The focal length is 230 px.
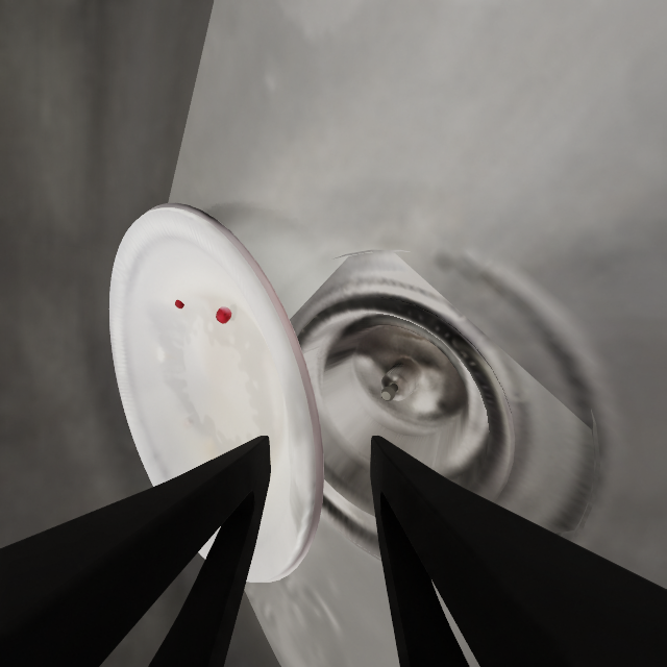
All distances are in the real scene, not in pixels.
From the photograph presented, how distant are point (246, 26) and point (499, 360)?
0.433 ft

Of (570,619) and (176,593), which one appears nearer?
(570,619)

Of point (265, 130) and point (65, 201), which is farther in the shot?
point (65, 201)

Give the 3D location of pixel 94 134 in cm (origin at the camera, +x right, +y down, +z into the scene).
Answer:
(-10.8, -8.9, 10.4)

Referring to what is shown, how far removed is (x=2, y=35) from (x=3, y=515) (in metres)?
0.210

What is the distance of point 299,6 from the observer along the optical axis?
2.65 inches

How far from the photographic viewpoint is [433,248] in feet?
0.205

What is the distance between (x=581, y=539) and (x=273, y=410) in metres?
0.095

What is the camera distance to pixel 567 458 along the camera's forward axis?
56 mm

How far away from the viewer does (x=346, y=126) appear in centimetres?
6.8

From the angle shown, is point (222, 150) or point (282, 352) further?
point (222, 150)

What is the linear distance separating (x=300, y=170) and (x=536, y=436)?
0.347ft

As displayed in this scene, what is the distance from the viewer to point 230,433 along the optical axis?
4.64 inches

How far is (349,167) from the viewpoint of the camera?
0.231 feet

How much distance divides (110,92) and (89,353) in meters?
0.153

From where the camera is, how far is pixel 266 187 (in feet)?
0.286

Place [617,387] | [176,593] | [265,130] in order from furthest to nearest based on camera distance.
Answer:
[176,593]
[265,130]
[617,387]

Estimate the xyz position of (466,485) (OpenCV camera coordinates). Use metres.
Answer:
(0.044, 0.050, 0.076)

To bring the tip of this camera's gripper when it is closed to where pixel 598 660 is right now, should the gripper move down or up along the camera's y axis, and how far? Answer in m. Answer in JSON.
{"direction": "up", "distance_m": 0.018}

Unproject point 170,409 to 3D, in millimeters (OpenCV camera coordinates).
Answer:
(-97, 45, 137)

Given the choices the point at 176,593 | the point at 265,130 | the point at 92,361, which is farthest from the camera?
the point at 92,361

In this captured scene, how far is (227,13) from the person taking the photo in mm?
79

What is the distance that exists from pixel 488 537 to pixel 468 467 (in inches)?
2.83

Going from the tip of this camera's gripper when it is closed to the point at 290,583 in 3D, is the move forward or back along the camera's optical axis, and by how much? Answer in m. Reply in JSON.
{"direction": "forward", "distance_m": 0.047}

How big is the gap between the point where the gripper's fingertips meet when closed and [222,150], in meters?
0.121

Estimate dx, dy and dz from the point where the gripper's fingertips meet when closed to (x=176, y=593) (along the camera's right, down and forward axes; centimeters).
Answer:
(-9.0, 11.9, 6.8)

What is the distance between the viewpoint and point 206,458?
0.127m
